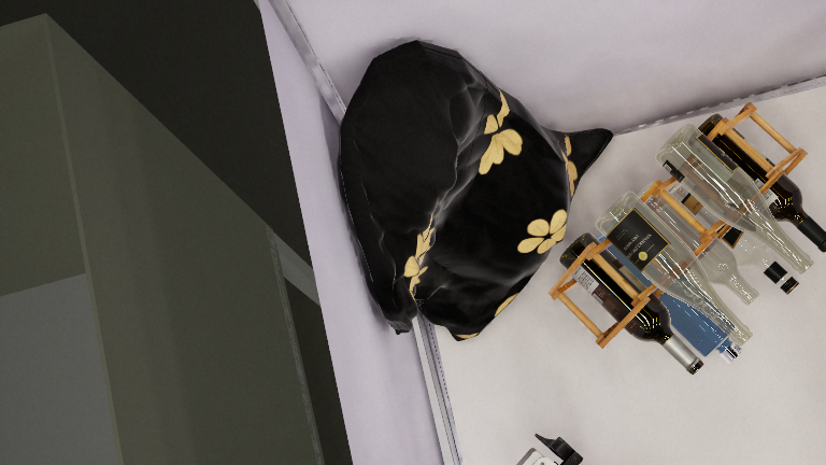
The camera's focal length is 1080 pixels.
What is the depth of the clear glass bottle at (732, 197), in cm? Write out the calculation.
True span ≈ 30.0 cm
Edge pixels: (670, 137), (807, 269)
Apparent span = √((807 − 670)² + (269 − 137)²) = 190 px
Distance = focal length × true span ÷ apparent span = 1080 × 30.0 ÷ 190 = 170.5 cm
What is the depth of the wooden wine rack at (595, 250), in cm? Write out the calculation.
True span ≈ 13.2 cm
Edge pixels: (574, 260), (632, 319)
Apparent span = √((632 − 574)² + (319 − 260)²) = 83 px
Distance = focal length × true span ÷ apparent span = 1080 × 13.2 ÷ 83 = 171.8 cm
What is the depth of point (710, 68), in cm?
187.5
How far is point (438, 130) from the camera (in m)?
1.425
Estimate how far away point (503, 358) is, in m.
1.954
